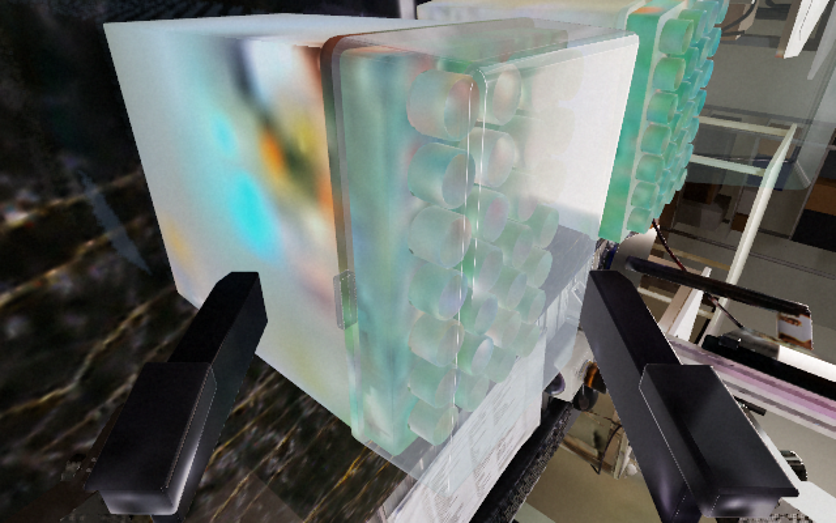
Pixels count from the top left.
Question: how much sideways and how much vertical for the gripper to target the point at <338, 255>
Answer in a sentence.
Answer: Jog 2.2 cm left and 1.0 cm up.

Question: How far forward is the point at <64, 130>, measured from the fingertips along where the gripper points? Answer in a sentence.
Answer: It's 7.3 cm.

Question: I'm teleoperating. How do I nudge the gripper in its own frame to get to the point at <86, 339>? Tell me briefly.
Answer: Roughly 14.0 cm left, 6.0 cm down and 5.8 cm forward.

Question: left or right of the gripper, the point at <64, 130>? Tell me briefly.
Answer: From what I can see, left.

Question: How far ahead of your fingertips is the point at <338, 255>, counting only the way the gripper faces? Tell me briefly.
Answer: Still 0.8 cm.

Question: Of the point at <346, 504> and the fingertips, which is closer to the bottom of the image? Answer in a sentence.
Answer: The point at <346, 504> is closer to the bottom edge than the fingertips.

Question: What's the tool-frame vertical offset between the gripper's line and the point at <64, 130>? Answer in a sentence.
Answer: Move 2.4 cm up.

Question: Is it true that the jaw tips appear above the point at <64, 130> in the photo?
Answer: No.

